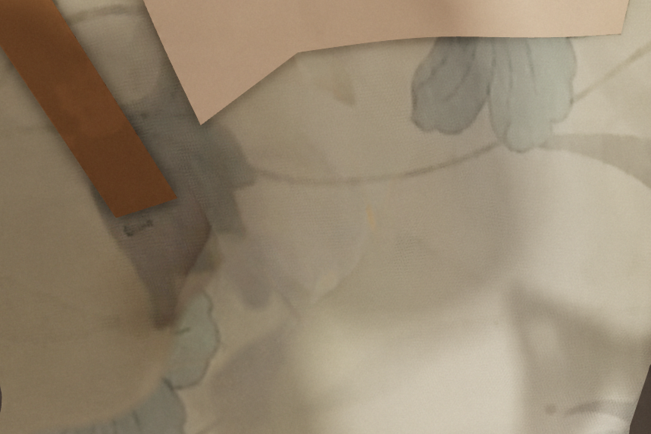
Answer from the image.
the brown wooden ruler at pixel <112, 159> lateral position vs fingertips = 80 mm left
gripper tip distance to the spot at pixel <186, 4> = 228 mm
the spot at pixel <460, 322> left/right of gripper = Right
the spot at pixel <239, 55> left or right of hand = Left
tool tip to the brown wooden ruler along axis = 196 mm
